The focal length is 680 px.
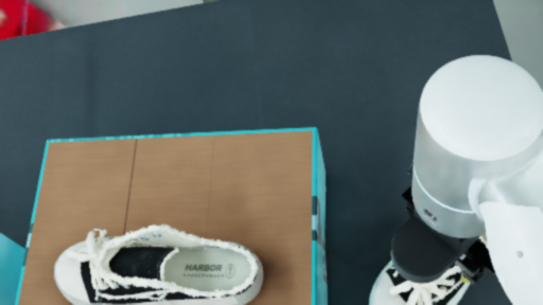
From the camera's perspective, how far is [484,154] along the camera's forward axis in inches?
20.31

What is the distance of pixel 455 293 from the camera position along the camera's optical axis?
0.876 metres

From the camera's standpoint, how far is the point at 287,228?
0.882 metres

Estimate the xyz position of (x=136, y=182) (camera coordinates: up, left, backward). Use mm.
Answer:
(-42, 189, -946)

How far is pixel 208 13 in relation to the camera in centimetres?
124.8

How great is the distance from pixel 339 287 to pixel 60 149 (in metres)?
0.455

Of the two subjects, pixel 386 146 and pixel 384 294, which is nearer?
pixel 384 294

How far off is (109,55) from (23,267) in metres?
0.468

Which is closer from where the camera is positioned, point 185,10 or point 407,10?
point 407,10

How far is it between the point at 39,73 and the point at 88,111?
140mm

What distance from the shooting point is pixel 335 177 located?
1.065 metres

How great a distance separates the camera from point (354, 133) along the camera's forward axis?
1.092 m

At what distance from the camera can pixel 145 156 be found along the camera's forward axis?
37.84 inches

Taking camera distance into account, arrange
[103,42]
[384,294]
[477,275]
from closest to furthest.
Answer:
[477,275] < [384,294] < [103,42]

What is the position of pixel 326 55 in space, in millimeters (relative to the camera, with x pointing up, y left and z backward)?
(167, -94, -1166)

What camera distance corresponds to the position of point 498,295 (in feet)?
3.105

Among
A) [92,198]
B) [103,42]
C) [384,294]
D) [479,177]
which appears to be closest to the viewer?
[479,177]

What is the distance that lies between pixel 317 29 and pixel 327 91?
0.130 metres

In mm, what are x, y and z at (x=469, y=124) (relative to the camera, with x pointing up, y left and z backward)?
(22, -152, -521)

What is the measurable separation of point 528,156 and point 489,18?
26.62 inches

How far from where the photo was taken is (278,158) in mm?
927

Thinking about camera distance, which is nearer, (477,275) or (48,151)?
(477,275)

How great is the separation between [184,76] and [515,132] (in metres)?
0.771
